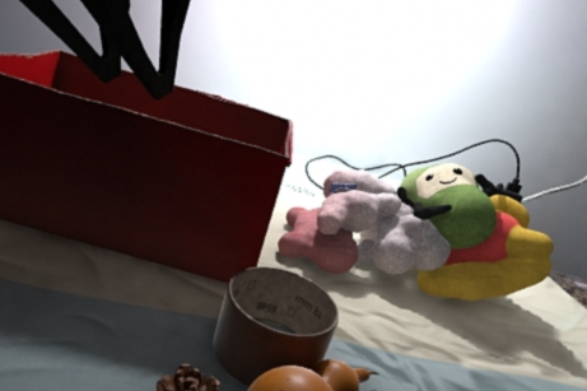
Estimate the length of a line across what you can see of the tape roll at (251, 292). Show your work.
Real span ≈ 7.5 cm
Opposite edges: (219, 315), (329, 344)
Span in the image = √((329 − 219)² + (344 − 315)²) = 114 px
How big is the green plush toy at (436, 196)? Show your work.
Real span ≈ 11.8 cm
Opposite edges: (402, 180), (496, 225)
Span in the image = √((496 − 402)² + (225 − 180)²) = 104 px
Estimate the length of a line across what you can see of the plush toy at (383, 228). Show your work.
Real span ≈ 15.0 cm
Opposite edges: (323, 185), (437, 267)
Span in the image = √((437 − 323)² + (267 − 185)²) = 140 px
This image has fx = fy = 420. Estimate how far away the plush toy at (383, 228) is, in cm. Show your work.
Depth = focal length × real span / span in the image = 420 × 15.0 / 140 = 45.0 cm
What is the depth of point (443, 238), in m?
0.430
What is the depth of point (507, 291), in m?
0.431
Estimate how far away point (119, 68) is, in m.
0.281
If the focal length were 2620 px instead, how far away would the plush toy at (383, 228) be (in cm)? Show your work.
Depth = focal length × real span / span in the image = 2620 × 15.0 / 140 = 280.7 cm
